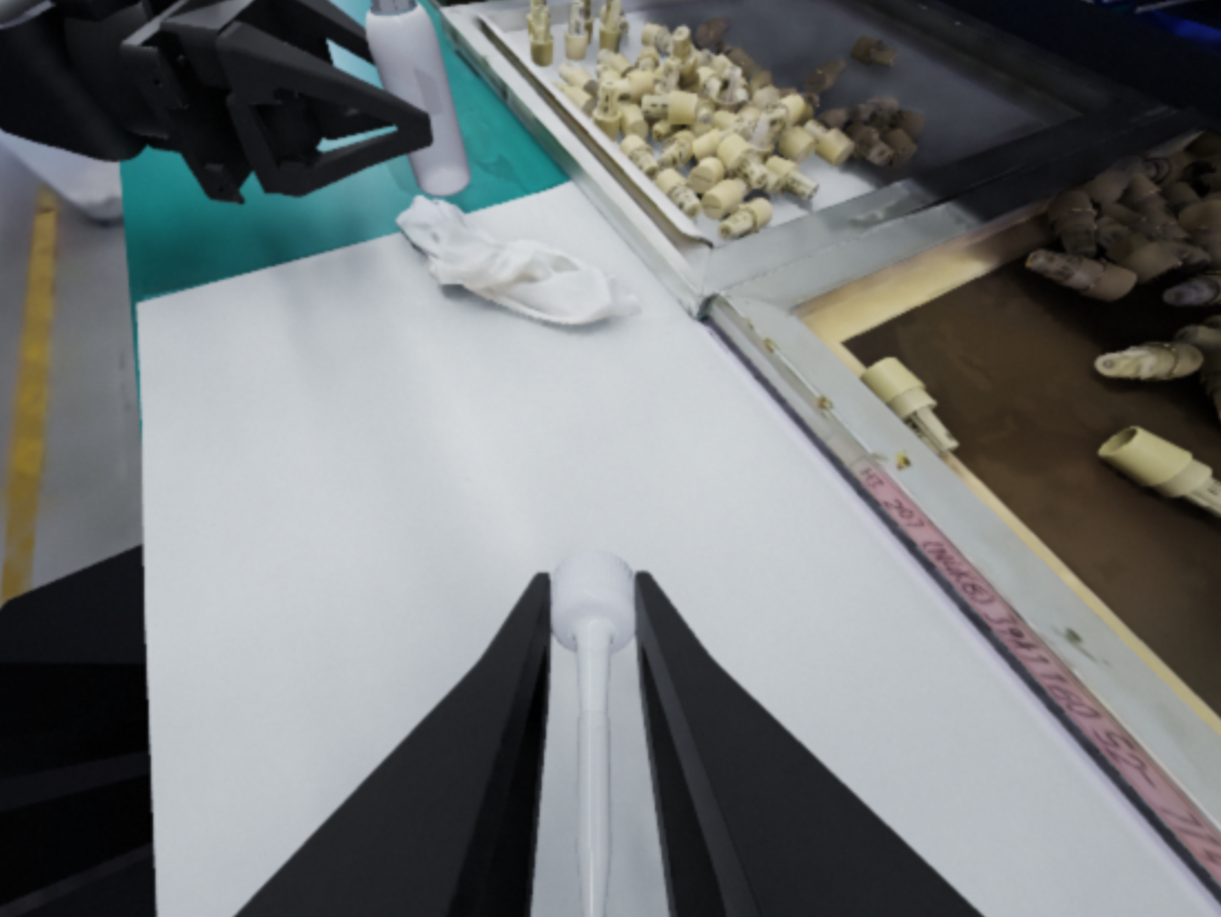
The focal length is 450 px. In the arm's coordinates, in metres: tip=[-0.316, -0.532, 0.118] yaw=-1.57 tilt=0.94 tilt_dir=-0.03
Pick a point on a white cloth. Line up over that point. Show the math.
White cloth: pixel (542, 291)
Where the gripper would land: (582, 624)
Gap right in the picture ≈ -0.021 m
Gap up in the picture ≈ 0.176 m
Picture right, in the arm's axes = (cos(yaw), sin(yaw)) = (cos(-1.57), sin(-1.57)) = (0.001, -1.000)
Picture up, in the arm's axes = (-sin(yaw), cos(yaw)) = (1.000, 0.001)
Move = gap right · picture right + gap up · picture up = -0.021 · (0.001, -1.000) + 0.176 · (1.000, 0.001) = (0.176, 0.021) m
New position = tip + move = (-0.316, -0.532) + (0.176, 0.021) = (-0.140, -0.511) m
Length of the move = √(0.176² + 0.021²) = 0.177 m
Lined up to begin with (within 0.02 m)? 0.177 ≥ 0.02, so no
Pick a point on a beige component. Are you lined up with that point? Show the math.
Beige component: pixel (1148, 469)
Where the gripper would land: (582, 624)
Gap right in the picture ≈ 0.266 m
Gap up in the picture ≈ 0.063 m
Picture right, in the arm's axes = (cos(yaw), sin(yaw)) = (cos(-1.57), sin(-1.57)) = (0.001, -1.000)
Picture up, in the arm's axes = (-sin(yaw), cos(yaw)) = (1.000, 0.001)
Move = gap right · picture right + gap up · picture up = 0.266 · (0.001, -1.000) + 0.063 · (1.000, 0.001) = (0.063, -0.266) m
New position = tip + move = (-0.316, -0.532) + (0.063, -0.266) = (-0.253, -0.798) m
Length of the move = √(0.063² + (-0.266)²) = 0.273 m
Lined up (within 0.02 m)? 0.273 ≥ 0.02, so no
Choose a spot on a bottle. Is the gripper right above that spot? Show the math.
Bottle: pixel (429, 87)
Where the gripper would land: (582, 624)
Gap right in the picture ≈ -0.070 m
Gap up in the picture ≈ 0.213 m
Picture right, in the arm's axes = (cos(yaw), sin(yaw)) = (cos(-1.57), sin(-1.57)) = (0.001, -1.000)
Picture up, in the arm's axes = (-sin(yaw), cos(yaw)) = (1.000, 0.001)
Move = gap right · picture right + gap up · picture up = -0.070 · (0.001, -1.000) + 0.213 · (1.000, 0.001) = (0.213, 0.070) m
New position = tip + move = (-0.316, -0.532) + (0.213, 0.070) = (-0.103, -0.462) m
Length of the move = √(0.213² + 0.070²) = 0.224 m
Lined up (within 0.02 m)? 0.224 ≥ 0.02, so no
